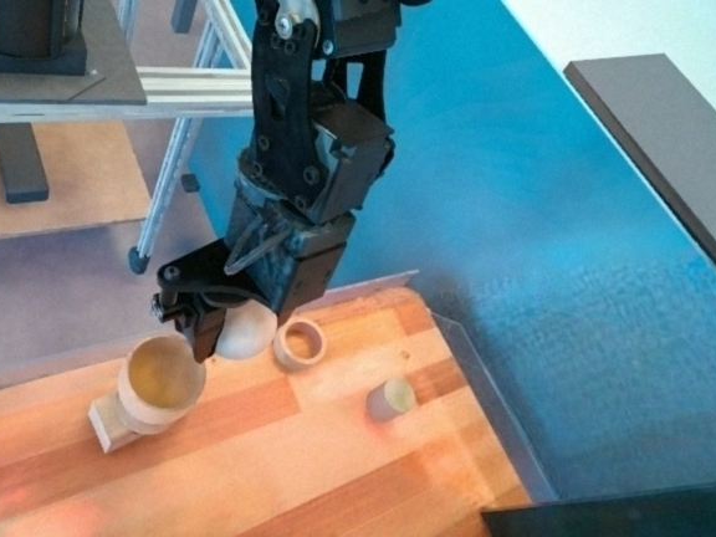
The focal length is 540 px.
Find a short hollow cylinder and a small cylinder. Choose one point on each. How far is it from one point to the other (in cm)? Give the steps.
Short hollow cylinder: pixel (320, 346), depth ~ 43.6 cm
Small cylinder: pixel (385, 405), depth ~ 41.7 cm
Difference in the image plane ~ 6.6 cm
Depth difference = 43.6 - 41.7 = 1.9 cm
Straight-line distance = sqrt(difference in the image plane**2 + depth difference**2) = sqrt(6.6**2 + 1.9**2) = 6.9 cm
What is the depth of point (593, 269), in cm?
45.7
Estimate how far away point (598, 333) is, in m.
0.459
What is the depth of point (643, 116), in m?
0.501
